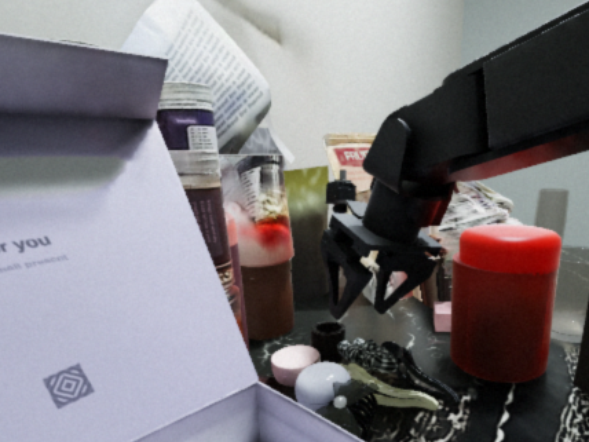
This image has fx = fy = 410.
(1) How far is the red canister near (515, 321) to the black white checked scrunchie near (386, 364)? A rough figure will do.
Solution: 5 inches
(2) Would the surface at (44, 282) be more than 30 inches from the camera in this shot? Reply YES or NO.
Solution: NO
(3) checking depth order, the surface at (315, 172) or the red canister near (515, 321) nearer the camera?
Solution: the red canister near (515, 321)
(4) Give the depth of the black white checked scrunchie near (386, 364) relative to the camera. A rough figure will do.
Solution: 15 inches
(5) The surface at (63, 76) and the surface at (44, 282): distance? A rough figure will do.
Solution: 5 inches
